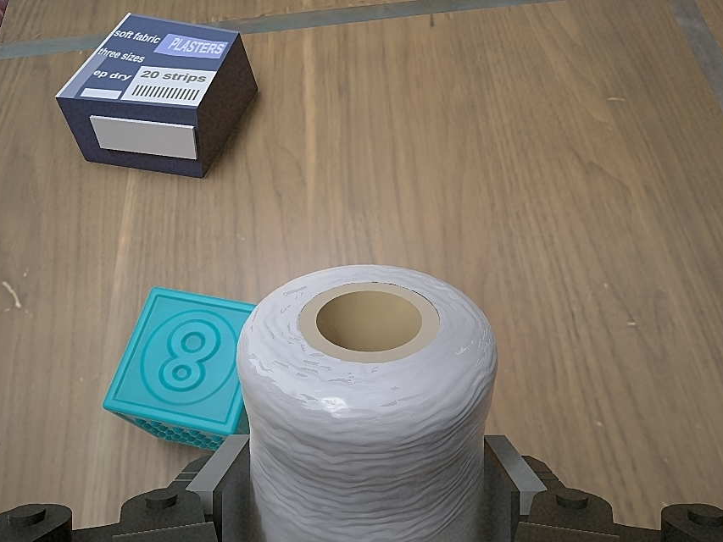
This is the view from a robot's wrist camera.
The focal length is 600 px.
Q: Which is nearer to the camera, would you say: the spot at [525, 364] or the white cylinder located at [361, 341]?
A: the white cylinder located at [361, 341]
Q: Quick one: the spot at [639, 452] or the spot at [71, 277], which is farther out from the camera?
A: the spot at [71, 277]
Q: What's the depth of the spot at [522, 158] in this frame? Say it as you would aloud.
A: thirteen inches
Q: Depth estimate for the spot at [481, 155], please. Say it as you would aloud.
A: thirteen inches
Q: How long would a straight line from the spot at [494, 190] to the white cylinder located at [361, 341] be? Say it as you would aloud.
A: nine inches
